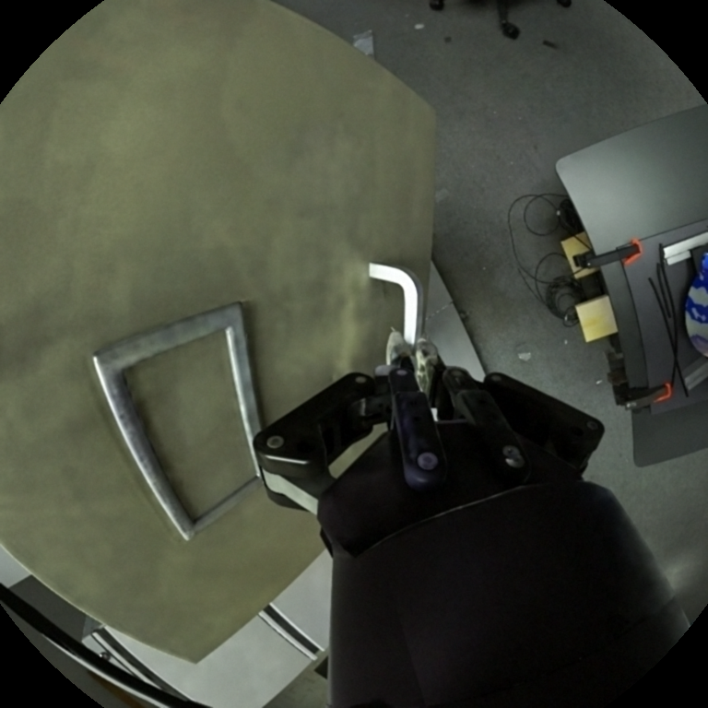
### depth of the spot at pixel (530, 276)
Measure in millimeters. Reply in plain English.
The distance from the camera to the spot at pixel (530, 276) is 1015 millimeters.

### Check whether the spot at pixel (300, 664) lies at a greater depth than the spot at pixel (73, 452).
Yes.

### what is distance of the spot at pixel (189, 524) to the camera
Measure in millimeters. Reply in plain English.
The spot at pixel (189, 524) lies at roughly 97 millimeters from the camera.

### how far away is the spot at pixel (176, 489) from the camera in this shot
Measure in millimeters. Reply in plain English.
The spot at pixel (176, 489) has a depth from the camera of 92 millimeters.

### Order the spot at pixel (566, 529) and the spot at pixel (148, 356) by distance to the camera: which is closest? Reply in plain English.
Comparing the spot at pixel (566, 529) with the spot at pixel (148, 356), the nearer to the camera is the spot at pixel (566, 529).

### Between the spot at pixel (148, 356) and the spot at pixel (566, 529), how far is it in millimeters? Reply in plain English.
Measured point to point, the spot at pixel (566, 529) and the spot at pixel (148, 356) are 105 millimeters apart.

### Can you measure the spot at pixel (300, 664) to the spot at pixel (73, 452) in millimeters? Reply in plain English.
The vector from the spot at pixel (300, 664) to the spot at pixel (73, 452) has a length of 760 millimeters.

